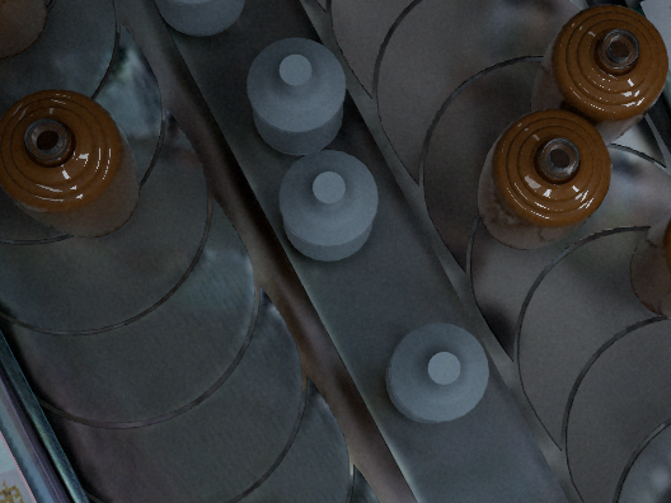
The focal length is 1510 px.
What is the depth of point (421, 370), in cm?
104.2
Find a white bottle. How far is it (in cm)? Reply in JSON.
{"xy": [325, 224], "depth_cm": 105.2}
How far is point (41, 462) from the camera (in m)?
1.09
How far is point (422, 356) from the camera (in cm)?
104.5
